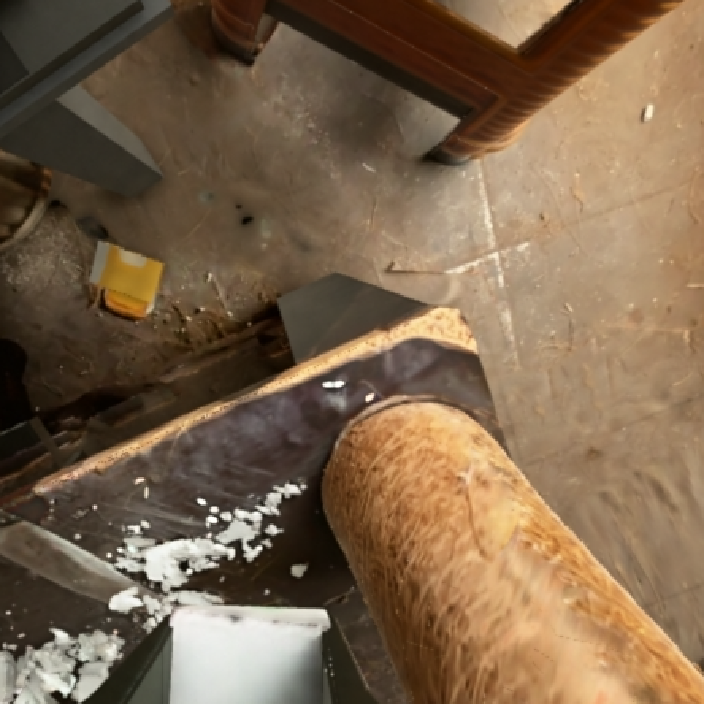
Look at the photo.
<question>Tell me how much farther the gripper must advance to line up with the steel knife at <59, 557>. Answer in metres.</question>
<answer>0.222</answer>
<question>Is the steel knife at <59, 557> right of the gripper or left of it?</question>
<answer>left</answer>
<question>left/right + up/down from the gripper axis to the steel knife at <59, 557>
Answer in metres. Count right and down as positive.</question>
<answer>-0.152, 0.055</answer>
